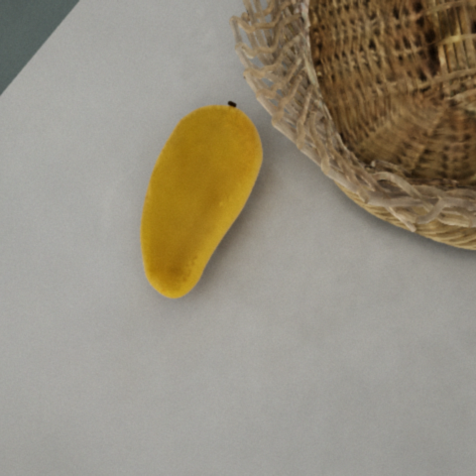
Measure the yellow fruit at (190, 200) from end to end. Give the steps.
Actual span ≈ 12.1 cm
Opposite edges: (150, 283), (237, 108)
Apparent span = √((237 - 150)² + (283 - 108)²) = 195 px
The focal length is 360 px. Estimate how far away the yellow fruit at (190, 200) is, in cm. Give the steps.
Depth = focal length × actual span / apparent span = 360 × 12.1 / 195 = 22.3 cm
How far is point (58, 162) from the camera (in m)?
0.323
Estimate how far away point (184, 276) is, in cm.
22.3
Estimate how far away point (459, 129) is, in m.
0.210
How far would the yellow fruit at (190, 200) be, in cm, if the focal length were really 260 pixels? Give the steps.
Depth = focal length × actual span / apparent span = 260 × 12.1 / 195 = 16.1 cm
